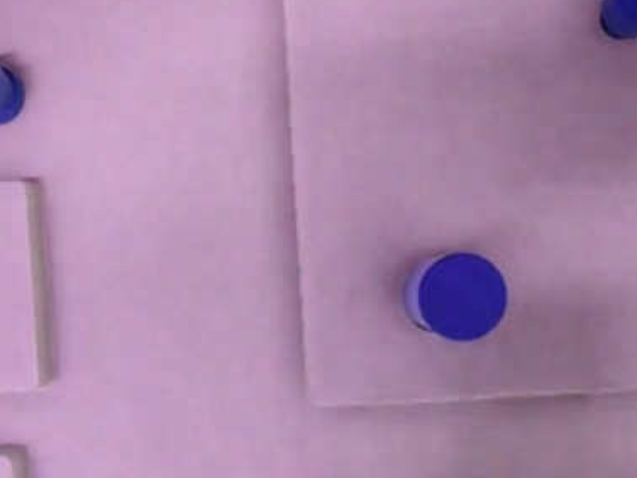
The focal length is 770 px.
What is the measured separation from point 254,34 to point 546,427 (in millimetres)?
119

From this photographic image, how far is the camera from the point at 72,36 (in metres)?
0.194

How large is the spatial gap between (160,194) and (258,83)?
0.036 meters

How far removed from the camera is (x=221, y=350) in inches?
7.43

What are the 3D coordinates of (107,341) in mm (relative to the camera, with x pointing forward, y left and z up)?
(190, 53, -26)

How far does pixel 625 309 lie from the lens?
173 millimetres

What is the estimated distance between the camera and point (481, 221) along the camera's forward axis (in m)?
0.175

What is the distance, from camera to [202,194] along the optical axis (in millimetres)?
191

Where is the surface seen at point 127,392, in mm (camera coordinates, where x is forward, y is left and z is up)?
(189, 47, -38)

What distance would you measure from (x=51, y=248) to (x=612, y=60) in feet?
0.456

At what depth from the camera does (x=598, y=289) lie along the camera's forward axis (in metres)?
0.173

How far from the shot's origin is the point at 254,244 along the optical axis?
0.624 feet

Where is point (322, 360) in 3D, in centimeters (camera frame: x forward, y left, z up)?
(17.4, -0.1, -2.8)

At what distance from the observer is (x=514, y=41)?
177 millimetres

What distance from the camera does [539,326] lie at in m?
0.173
